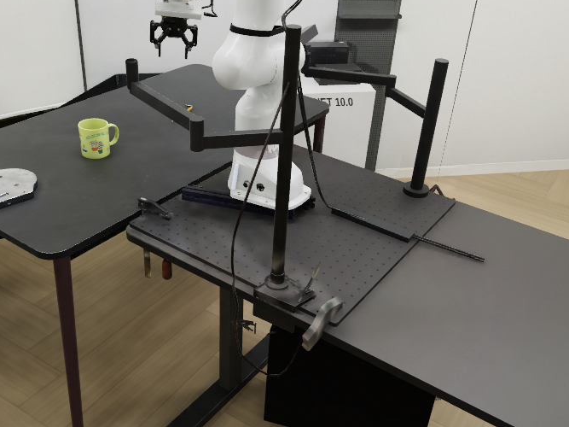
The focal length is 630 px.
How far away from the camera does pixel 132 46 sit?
2.850 m

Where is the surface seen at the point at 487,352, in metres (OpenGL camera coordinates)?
(0.403, -0.275, -1.245)

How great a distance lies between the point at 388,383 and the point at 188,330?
2.889ft

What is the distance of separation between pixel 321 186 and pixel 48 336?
1.229 m

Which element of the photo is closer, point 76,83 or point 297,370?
point 297,370

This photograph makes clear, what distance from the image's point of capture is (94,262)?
270.4 cm

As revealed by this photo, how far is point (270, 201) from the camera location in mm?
1586

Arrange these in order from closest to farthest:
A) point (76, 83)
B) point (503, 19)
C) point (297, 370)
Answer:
1. point (297, 370)
2. point (76, 83)
3. point (503, 19)

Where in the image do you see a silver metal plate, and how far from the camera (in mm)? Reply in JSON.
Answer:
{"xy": [15, 190], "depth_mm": 1662}

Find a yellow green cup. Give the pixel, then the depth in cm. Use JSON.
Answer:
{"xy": [93, 145], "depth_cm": 186.1}

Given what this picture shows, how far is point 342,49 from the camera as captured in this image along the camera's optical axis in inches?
116.73

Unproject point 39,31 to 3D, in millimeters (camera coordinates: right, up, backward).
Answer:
(-1058, 787, -2730)

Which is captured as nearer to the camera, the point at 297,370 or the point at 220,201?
the point at 220,201

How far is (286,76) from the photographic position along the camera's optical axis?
1116 millimetres

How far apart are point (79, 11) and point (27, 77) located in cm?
38.3

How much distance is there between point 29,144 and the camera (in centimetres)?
193.8

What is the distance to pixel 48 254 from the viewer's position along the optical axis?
57.96 inches

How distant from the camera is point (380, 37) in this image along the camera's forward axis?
3097mm

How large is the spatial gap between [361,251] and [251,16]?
594 millimetres
